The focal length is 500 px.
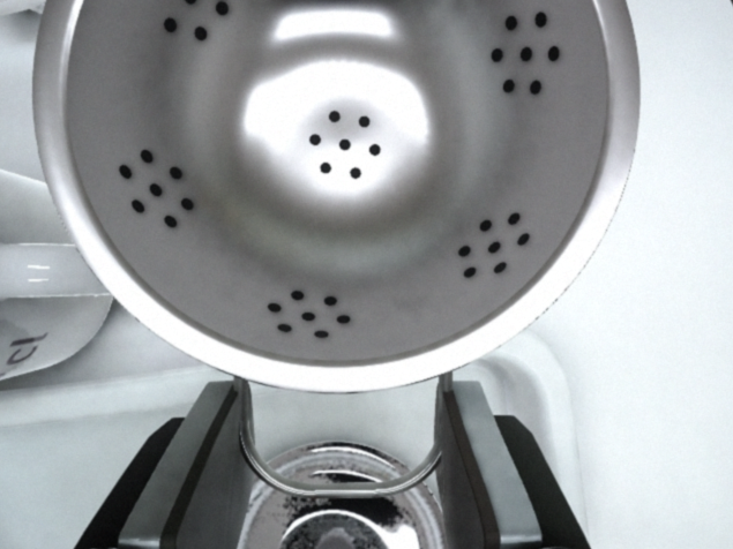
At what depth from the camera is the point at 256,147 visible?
4.49 inches

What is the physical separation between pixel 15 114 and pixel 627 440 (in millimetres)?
300

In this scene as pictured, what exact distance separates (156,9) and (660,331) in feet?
0.71

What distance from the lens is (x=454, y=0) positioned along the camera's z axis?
105mm

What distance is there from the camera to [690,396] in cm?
21.4

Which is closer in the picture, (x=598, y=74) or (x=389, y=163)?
(x=598, y=74)

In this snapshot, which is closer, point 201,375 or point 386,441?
point 201,375

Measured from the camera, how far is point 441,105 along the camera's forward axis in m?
0.11

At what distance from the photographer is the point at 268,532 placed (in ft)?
0.66

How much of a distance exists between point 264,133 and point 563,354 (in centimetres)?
16.2

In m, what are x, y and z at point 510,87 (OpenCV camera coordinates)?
(0.030, -0.039, 0.104)

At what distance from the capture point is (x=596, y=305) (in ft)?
0.70

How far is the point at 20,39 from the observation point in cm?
21.8

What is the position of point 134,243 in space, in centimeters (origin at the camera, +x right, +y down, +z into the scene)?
(-4.0, -0.5, 8.7)

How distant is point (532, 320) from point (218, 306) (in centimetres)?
5.5

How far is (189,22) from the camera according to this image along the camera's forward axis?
0.10 m

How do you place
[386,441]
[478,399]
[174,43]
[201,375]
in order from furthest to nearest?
[386,441] > [201,375] > [174,43] > [478,399]

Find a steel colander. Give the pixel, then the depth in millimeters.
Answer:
[300,143], 115 millimeters
